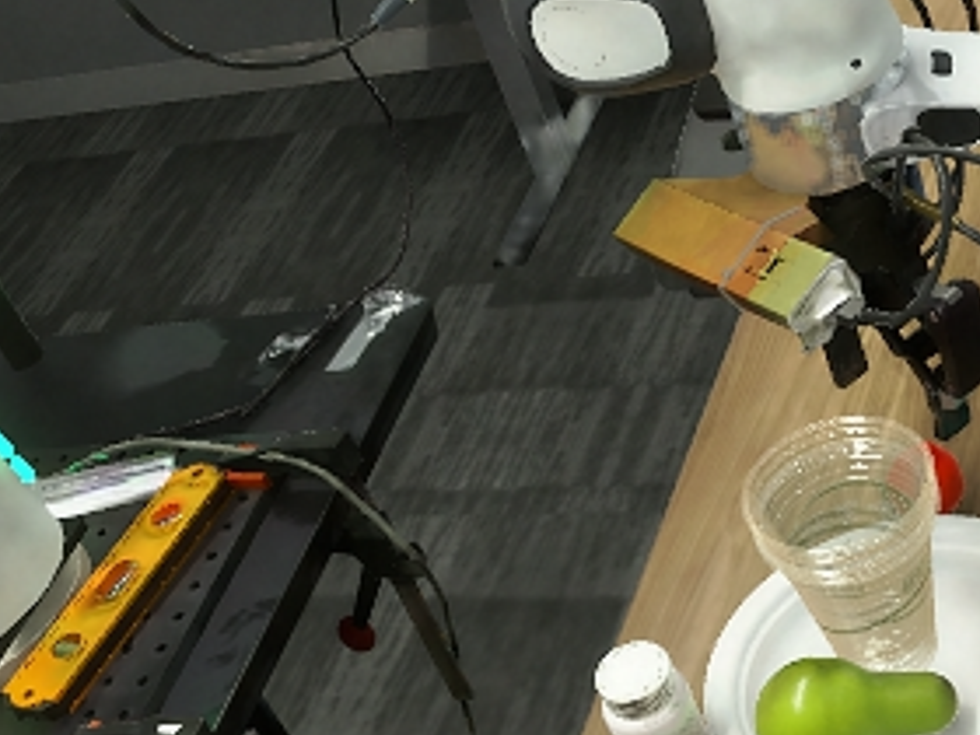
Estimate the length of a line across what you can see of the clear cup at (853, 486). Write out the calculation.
Actual span ≈ 9.3 cm
Endpoints: (742, 486), (931, 486)
Span in pixels = 931 - 742 = 189 px
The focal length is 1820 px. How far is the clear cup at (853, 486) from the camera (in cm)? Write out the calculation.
Depth = focal length · actual span / span in pixels = 1820 · 9.3 / 189 = 89.6 cm
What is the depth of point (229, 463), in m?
1.160
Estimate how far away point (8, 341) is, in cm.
137.9
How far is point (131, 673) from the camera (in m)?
1.073
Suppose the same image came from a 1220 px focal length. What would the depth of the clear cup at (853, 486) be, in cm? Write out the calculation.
Depth = focal length · actual span / span in pixels = 1220 · 9.3 / 189 = 60.0 cm
